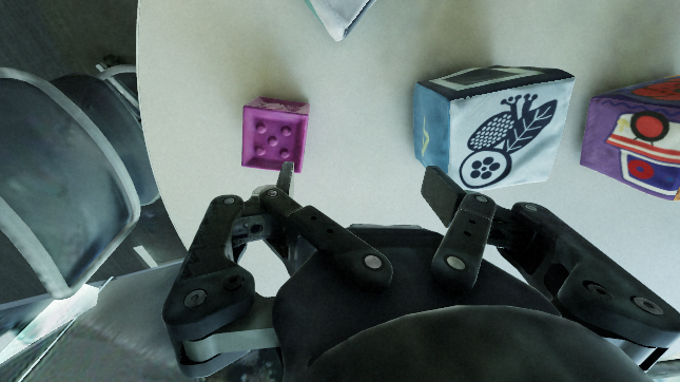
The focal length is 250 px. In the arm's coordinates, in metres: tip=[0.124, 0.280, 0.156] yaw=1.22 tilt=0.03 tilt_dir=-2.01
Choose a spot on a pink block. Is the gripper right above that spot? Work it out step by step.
Pink block: pixel (270, 120)
Spot straight below the gripper: (343, 128)
Gap right in the picture ≈ -0.067 m
Gap up in the picture ≈ 0.019 m
Picture right, in the arm's axes = (cos(yaw), sin(yaw)) = (cos(1.22), sin(1.22)) = (0.344, 0.939)
Picture up, in the arm's axes = (-sin(yaw), cos(yaw)) = (-0.939, 0.344)
Move = gap right × picture right + gap up × picture up = -0.067 × (0.344, 0.939) + 0.019 × (-0.939, 0.344) = (-0.041, -0.056) m
Goal = tip + move = (0.124, 0.280) + (-0.041, -0.056) = (0.083, 0.224) m
Distance to move = √((-0.041)² + (-0.056)²) = 0.069 m
Lined up (within 0.02 m)? 0.069 ≥ 0.02, so no
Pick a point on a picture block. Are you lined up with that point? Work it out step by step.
Picture block: pixel (463, 109)
Spot straight below the gripper: (343, 128)
Gap right in the picture ≈ 0.070 m
Gap up in the picture ≈ 0.041 m
Picture right, in the arm's axes = (cos(yaw), sin(yaw)) = (cos(1.22), sin(1.22)) = (0.344, 0.939)
Picture up, in the arm's axes = (-sin(yaw), cos(yaw)) = (-0.939, 0.344)
Move = gap right × picture right + gap up × picture up = 0.070 × (0.344, 0.939) + 0.041 × (-0.939, 0.344) = (-0.014, 0.080) m
Goal = tip + move = (0.124, 0.280) + (-0.014, 0.080) = (0.110, 0.360) m
Distance to move = √((-0.014)² + 0.080²) = 0.081 m
Lined up (within 0.02 m)? 0.081 ≥ 0.02, so no
